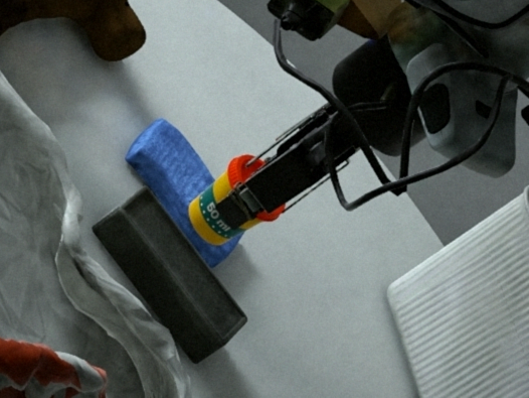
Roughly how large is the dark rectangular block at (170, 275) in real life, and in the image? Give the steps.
Physical size ~ 12.5 cm
Edges: (117, 205), (224, 345)
Size in pixels = sqrt((224 - 117)**2 + (345 - 205)**2) = 176 px
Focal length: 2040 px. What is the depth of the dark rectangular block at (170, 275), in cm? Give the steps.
Distance = focal length * physical size / size in pixels = 2040 * 12.5 / 176 = 144.9 cm
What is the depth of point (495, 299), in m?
1.635
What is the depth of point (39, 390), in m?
1.158
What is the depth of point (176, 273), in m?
1.462
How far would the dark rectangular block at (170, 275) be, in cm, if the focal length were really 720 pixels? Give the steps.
Distance = focal length * physical size / size in pixels = 720 * 12.5 / 176 = 51.1 cm
